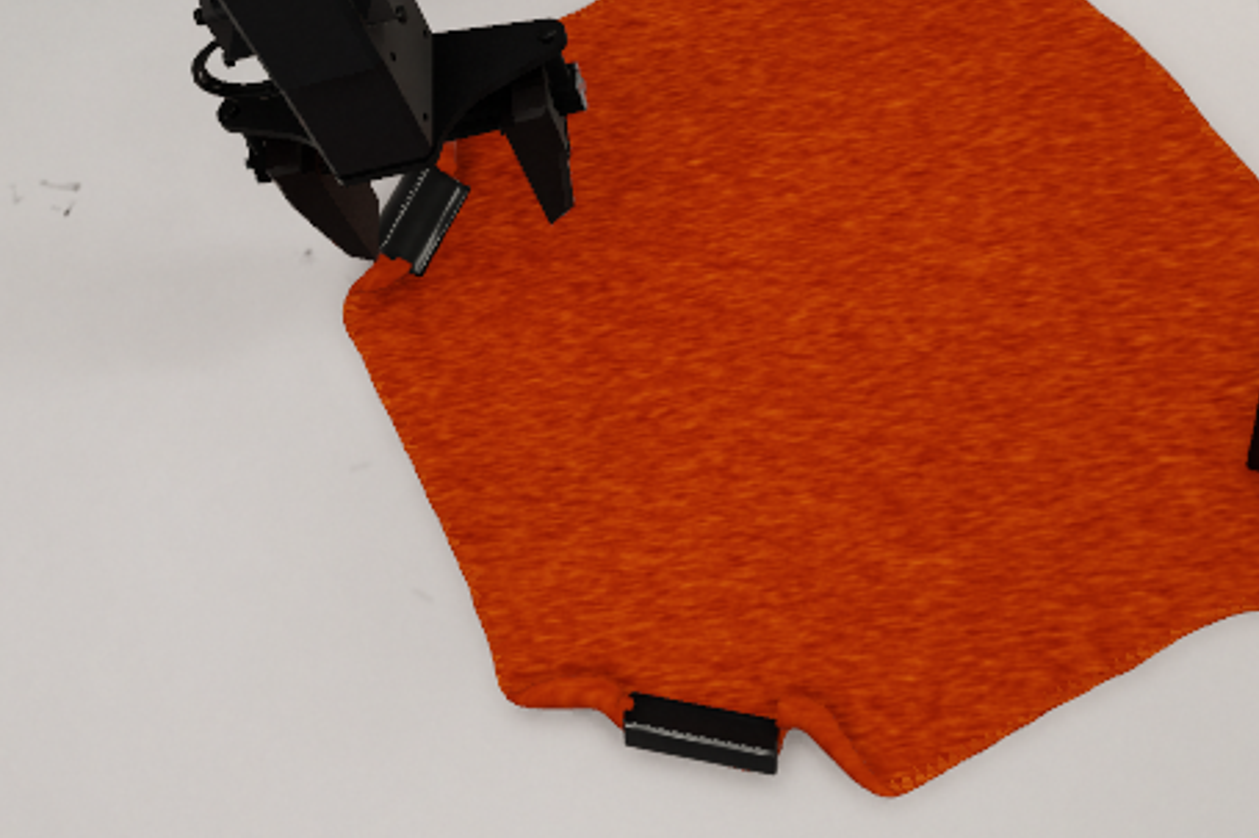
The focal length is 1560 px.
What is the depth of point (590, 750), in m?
0.501
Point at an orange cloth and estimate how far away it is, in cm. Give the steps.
Position in the image: (1061, 383)
Edges: (448, 544), (1239, 157)
Size in pixels = √((1239 − 448)² + (544 − 157)²) = 881 px
Physical size ≈ 30.3 cm
Depth = focal length × physical size / size in pixels = 1560 × 30.3 / 881 = 53.7 cm
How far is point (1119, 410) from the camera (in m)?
0.511
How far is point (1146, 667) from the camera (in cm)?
48.2
